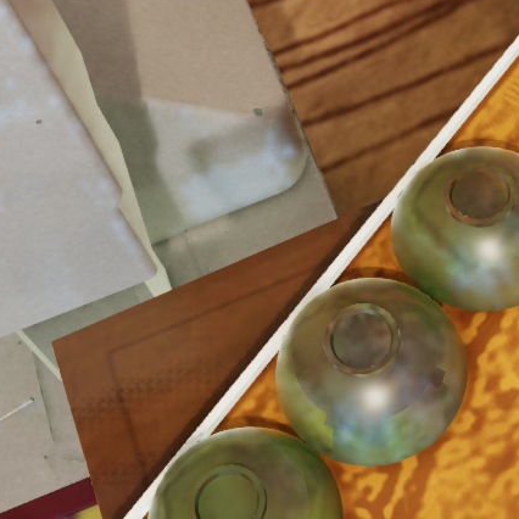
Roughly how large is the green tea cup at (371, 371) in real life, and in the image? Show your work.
Actual size ≈ 7.9 cm
Opposite edges: (303, 440), (439, 304)
Size in the image = √((439 - 303)² + (440 - 304)²) = 192 px
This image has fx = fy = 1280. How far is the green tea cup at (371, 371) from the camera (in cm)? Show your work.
Depth = focal length × actual size / size in the image = 1280 × 7.9 / 192 = 52.7 cm
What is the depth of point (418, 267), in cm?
54.5
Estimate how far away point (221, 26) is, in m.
1.311
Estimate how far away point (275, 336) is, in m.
0.551
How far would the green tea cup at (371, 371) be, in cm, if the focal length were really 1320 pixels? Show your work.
Depth = focal length × actual size / size in the image = 1320 × 7.9 / 192 = 54.3 cm
